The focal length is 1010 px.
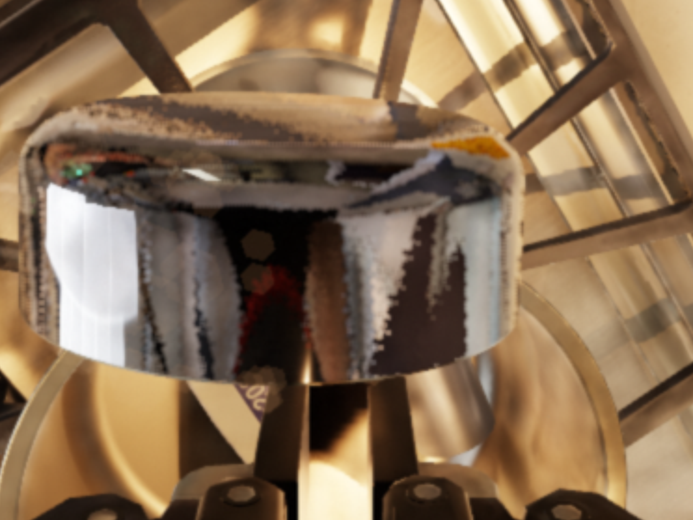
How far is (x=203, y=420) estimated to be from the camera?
37.2 cm

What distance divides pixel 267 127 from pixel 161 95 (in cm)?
3.5

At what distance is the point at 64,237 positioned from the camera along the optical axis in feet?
0.371

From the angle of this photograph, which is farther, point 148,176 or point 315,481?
point 315,481

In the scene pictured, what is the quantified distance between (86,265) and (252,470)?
0.057 metres

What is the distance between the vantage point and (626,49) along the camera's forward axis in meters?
0.360

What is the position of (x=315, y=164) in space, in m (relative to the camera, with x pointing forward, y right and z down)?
(0.107, -0.003, -0.010)

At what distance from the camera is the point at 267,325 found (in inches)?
4.21

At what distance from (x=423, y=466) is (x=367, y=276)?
0.058 m

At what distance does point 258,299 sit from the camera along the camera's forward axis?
106 millimetres

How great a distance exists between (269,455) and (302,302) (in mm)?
55

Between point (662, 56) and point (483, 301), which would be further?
point (662, 56)

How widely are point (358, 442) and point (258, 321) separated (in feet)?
0.270

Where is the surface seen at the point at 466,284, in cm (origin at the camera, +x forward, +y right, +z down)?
(11.6, 1.4, 0.3)

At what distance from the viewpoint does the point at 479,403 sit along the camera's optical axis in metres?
0.357

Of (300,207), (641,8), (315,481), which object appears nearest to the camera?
(300,207)

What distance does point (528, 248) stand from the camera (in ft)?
1.242

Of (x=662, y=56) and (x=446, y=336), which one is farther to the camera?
(x=662, y=56)

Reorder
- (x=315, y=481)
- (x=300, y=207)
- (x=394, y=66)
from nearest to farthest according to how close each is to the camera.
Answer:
(x=300, y=207), (x=315, y=481), (x=394, y=66)

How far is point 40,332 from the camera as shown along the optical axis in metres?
0.120

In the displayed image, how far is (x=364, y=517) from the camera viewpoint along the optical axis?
0.620 feet

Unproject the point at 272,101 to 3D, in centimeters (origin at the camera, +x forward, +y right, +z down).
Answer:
(14.4, -1.0, -2.2)

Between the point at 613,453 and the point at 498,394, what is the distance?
92mm
